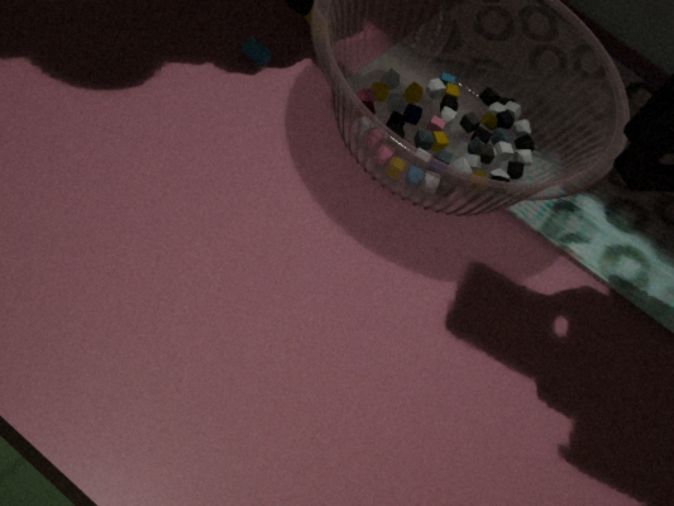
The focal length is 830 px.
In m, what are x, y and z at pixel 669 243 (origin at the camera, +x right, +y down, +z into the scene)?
(0.184, -0.005, 0.458)

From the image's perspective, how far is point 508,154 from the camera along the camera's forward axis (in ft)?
1.43

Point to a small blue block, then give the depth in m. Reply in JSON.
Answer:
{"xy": [259, 56], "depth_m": 0.438}

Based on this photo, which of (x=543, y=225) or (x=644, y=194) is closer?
(x=543, y=225)

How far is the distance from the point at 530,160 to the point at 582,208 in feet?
0.14

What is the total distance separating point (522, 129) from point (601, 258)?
0.264 feet

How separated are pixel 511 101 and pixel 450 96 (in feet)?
0.11

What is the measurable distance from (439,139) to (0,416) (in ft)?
0.81

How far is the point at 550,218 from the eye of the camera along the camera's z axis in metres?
0.44

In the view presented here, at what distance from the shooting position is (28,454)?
0.31m

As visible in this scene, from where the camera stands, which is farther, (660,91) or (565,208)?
(565,208)

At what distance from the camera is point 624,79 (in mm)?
533

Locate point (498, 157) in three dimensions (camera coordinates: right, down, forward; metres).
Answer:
(0.085, -0.050, 0.437)

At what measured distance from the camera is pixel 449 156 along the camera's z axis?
16.88 inches

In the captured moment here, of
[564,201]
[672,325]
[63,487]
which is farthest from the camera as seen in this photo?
[564,201]

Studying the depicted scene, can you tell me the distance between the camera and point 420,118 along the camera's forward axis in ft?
1.45

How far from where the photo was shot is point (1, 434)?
315 mm

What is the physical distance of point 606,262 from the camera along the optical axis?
43.4 cm
